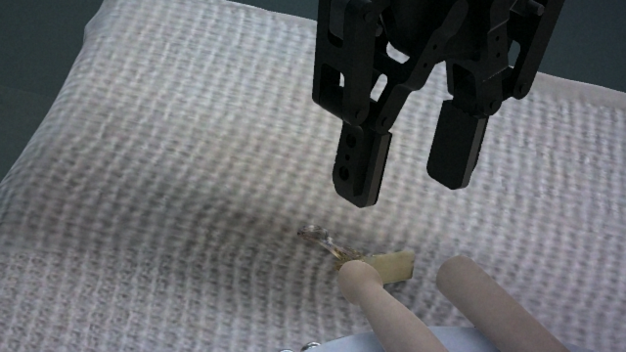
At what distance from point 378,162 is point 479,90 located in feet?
0.21

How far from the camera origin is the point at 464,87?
1.12 m

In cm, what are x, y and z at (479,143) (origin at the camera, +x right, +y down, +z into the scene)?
(7.7, -1.5, 113.4)

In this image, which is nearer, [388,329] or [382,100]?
[388,329]

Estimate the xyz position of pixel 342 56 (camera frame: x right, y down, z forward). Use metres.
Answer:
(0.013, -0.051, 1.044)

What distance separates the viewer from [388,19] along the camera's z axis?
1070 millimetres

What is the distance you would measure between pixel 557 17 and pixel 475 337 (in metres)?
0.35

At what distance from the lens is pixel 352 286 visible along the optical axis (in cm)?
79.6

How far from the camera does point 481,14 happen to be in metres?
1.08

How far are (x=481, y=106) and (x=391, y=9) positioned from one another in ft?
0.28

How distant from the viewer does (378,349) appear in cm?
78.4

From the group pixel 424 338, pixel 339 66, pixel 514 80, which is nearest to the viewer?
pixel 424 338

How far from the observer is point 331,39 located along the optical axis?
104.9 centimetres

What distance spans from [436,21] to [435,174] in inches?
4.11

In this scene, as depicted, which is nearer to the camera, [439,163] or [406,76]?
[406,76]

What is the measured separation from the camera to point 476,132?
1122 mm

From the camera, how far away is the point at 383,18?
3.504ft

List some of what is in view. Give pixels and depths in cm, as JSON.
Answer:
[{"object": "yellow binder clip", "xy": [394, 272], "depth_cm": 113.8}, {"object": "wooden drumstick", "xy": [463, 273], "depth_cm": 81.6}]
